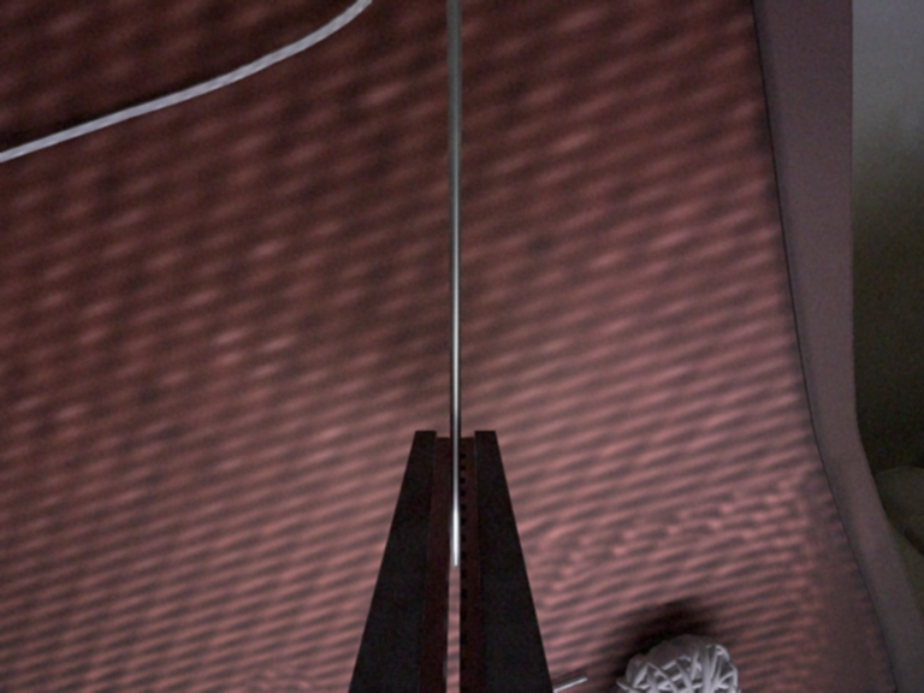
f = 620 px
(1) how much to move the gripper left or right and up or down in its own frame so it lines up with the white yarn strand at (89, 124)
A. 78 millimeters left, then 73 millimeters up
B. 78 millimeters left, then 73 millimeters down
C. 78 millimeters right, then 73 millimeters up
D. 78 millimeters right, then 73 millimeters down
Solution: A
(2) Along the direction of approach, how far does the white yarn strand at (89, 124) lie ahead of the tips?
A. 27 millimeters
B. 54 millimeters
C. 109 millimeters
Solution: A
